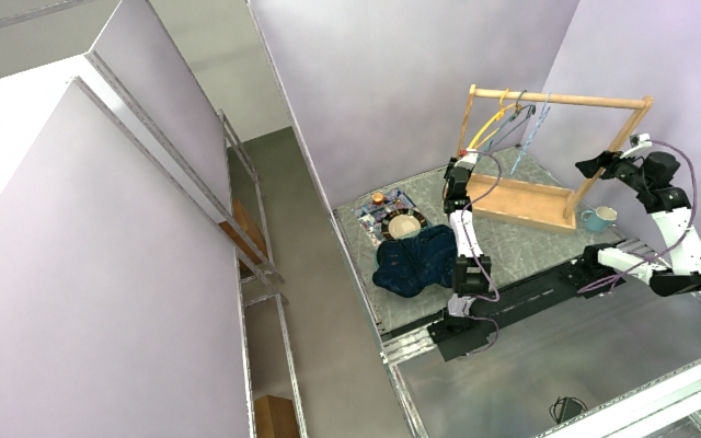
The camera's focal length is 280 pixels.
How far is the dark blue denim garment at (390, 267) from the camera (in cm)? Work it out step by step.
True span ≈ 22.9 cm
Edges: (381, 249), (405, 297)
Span in the image = sqrt((405 - 381)^2 + (297 - 249)^2) = 54 px
Depth = focal length * true span / span in the image = 280 * 22.9 / 54 = 118.7 cm
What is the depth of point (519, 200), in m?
1.402
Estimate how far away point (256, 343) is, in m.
2.114
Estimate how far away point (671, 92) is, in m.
0.930
